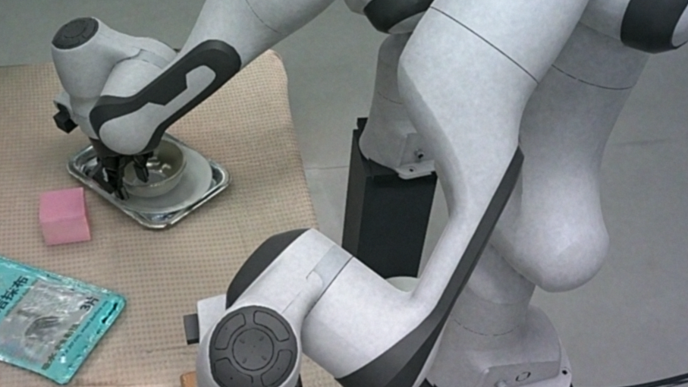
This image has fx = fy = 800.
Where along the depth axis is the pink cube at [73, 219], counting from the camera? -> 1.29 m
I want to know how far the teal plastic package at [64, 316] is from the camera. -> 1.18 m
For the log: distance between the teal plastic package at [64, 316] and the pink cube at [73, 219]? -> 0.18 m
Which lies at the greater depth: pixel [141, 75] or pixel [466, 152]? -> Pixel [141, 75]
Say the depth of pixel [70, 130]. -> 1.26 m
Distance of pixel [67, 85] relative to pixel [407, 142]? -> 0.60 m
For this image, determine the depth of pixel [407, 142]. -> 1.45 m
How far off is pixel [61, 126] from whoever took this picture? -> 1.26 m
